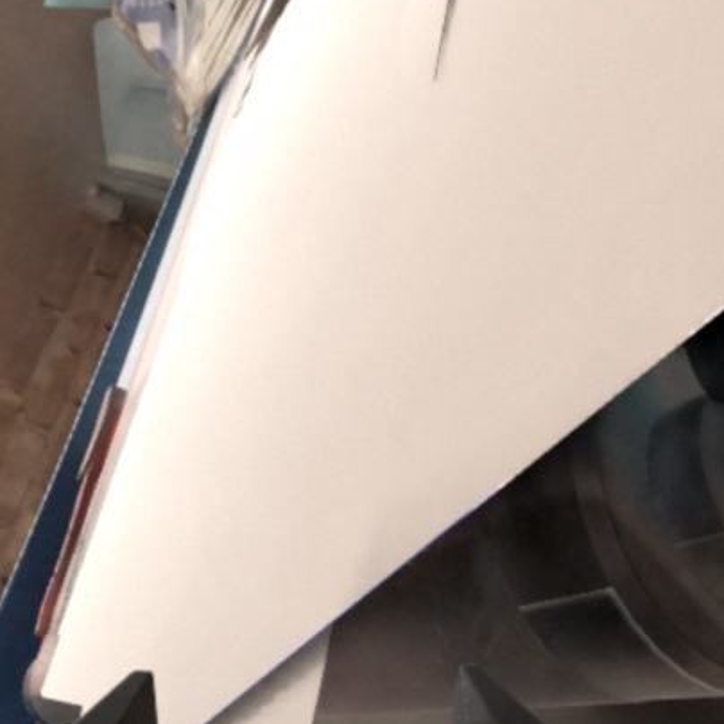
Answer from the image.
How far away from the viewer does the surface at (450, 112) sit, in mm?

189 mm

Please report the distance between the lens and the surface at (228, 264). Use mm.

369 mm

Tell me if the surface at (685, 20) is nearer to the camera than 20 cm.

yes

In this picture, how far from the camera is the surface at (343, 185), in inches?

9.7 in

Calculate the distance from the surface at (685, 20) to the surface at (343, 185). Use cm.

13.6 cm

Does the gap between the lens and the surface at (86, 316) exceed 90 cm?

yes

